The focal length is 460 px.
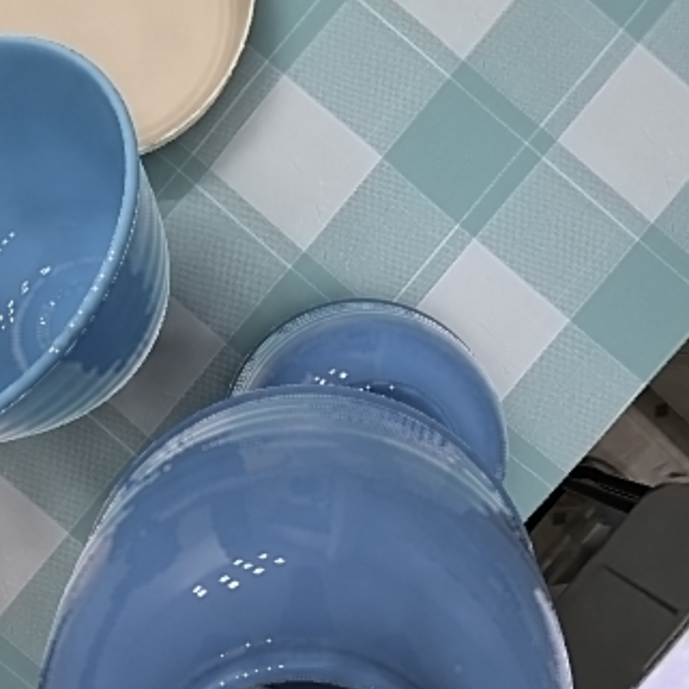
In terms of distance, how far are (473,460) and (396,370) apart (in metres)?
0.06

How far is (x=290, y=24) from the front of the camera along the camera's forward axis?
307 millimetres

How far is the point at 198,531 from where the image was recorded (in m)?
0.09

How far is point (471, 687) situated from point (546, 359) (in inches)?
9.35

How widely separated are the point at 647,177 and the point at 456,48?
14.1 centimetres

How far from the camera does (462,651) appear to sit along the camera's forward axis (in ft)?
0.28

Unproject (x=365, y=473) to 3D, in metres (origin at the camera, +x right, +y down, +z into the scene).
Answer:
(0.004, 0.033, 0.106)

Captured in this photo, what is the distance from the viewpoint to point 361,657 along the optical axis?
7.9 cm

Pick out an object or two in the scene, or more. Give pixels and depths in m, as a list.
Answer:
- blue bowl [237, 647]: 0.079 m

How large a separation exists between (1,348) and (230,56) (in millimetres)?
210

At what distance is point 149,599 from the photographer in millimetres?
85

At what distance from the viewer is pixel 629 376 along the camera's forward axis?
0.29 meters

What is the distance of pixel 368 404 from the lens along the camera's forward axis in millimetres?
157

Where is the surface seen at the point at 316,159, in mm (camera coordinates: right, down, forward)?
(-20, -104, 298)

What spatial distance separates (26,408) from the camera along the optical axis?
0.14 m
